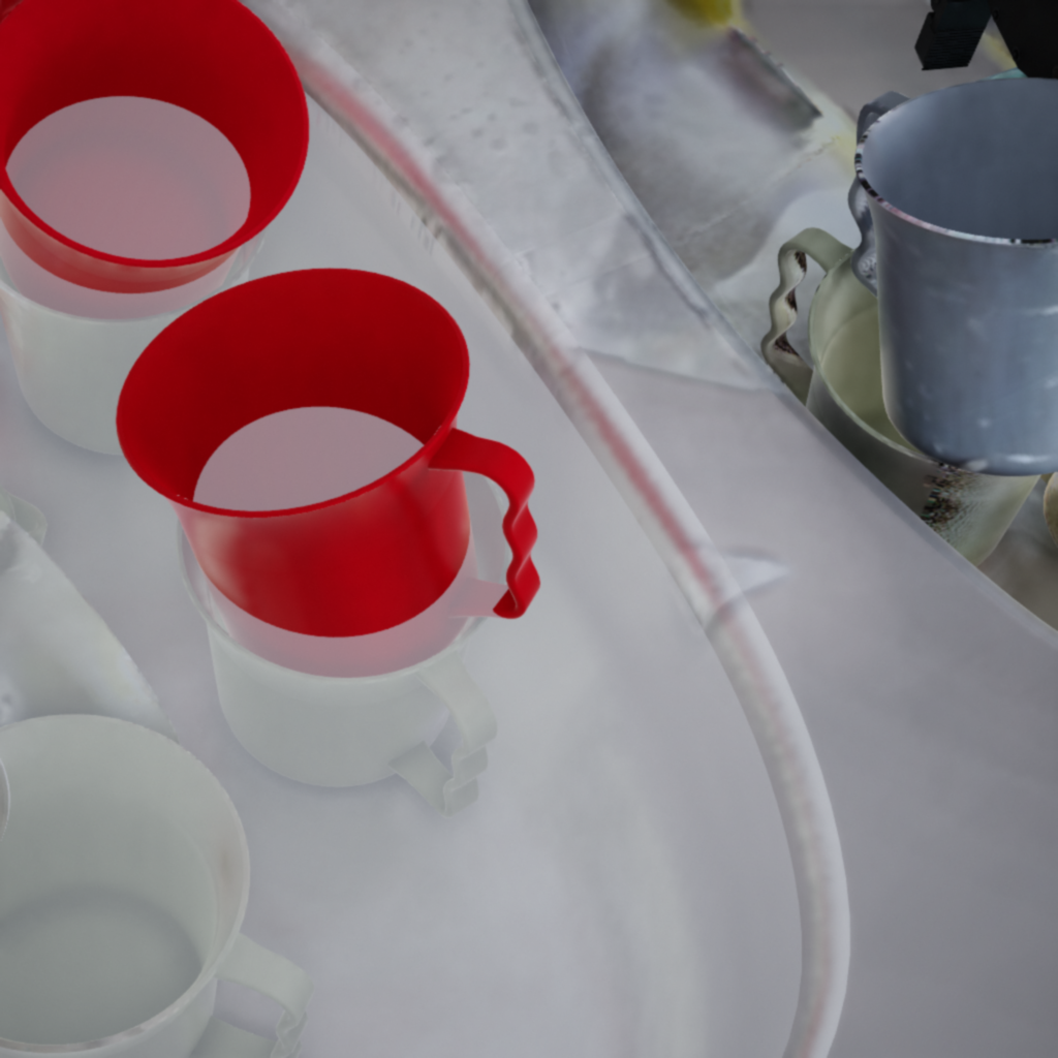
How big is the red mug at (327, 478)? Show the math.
Physical span ≈ 9.8 cm
Endpoints: (305, 269), (345, 637)
Apparent span = √((345 - 305)² + (637 - 269)²) = 370 px
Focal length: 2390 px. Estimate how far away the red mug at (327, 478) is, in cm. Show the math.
Distance from the camera = focal length × physical span / apparent span = 2390 × 9.8 / 370 = 63.3 cm
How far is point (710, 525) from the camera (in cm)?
62.1
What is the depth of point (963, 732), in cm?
59.4
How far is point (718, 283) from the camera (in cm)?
80.4
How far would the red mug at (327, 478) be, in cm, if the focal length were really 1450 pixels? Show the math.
Distance from the camera = focal length × physical span / apparent span = 1450 × 9.8 / 370 = 38.4 cm
